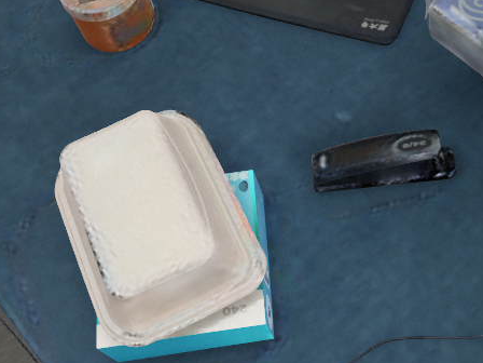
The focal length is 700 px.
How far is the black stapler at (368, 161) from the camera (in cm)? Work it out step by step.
Actual size: about 12.8 cm
Opposite edges: (312, 167), (453, 152)
Size in the image = sqrt((453 - 312)^2 + (167 - 152)^2) = 142 px
Depth = focal length * actual size / size in the image = 700 * 12.8 / 142 = 63.1 cm
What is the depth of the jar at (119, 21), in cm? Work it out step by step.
Actual size: about 7.8 cm
Opposite edges: (85, 39), (152, 6)
Size in the image = sqrt((152 - 85)^2 + (39 - 6)^2) = 75 px
Depth = focal length * actual size / size in the image = 700 * 7.8 / 75 = 72.8 cm
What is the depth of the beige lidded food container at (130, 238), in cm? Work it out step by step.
Actual size: about 16.9 cm
Opposite edges: (105, 127), (197, 320)
Size in the image = sqrt((197 - 105)^2 + (320 - 127)^2) = 214 px
Depth = focal length * actual size / size in the image = 700 * 16.9 / 214 = 55.3 cm
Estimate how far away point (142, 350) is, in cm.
59.0
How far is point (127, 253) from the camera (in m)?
0.519
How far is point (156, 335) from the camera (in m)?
0.544
